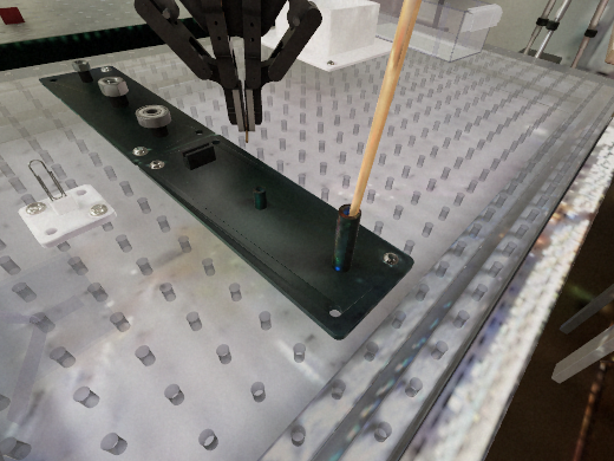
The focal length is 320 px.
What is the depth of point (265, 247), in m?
0.188
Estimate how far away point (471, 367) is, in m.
0.181
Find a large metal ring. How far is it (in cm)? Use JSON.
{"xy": [149, 117], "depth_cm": 24.5}
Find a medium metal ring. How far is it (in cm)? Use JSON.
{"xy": [105, 84], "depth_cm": 27.3}
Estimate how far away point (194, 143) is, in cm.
25.9
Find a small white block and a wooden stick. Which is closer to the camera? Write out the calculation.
Small white block: at (61, 214), depth ≈ 19.0 cm
Wooden stick: at (403, 33), depth ≈ 10.0 cm
Depths: 10.0 < 19.0
Answer: wooden stick
